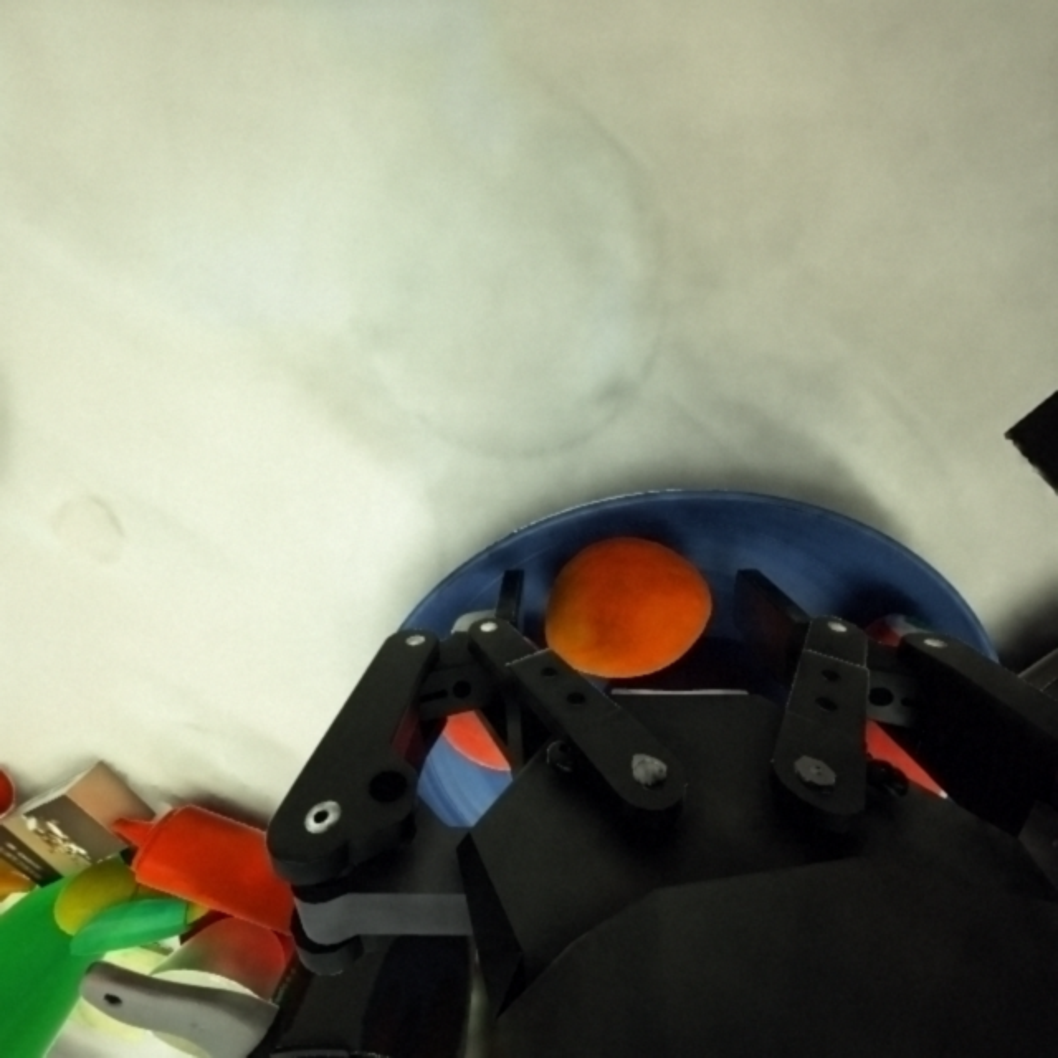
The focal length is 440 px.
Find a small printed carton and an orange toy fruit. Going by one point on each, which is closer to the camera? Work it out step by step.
Small printed carton: pixel (60, 835), depth: about 23.4 cm
Orange toy fruit: pixel (624, 624), depth: about 13.7 cm
Depths: 13.7 < 23.4
Answer: orange toy fruit
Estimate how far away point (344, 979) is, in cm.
18.9
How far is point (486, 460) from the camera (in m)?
0.174
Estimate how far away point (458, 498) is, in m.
0.180
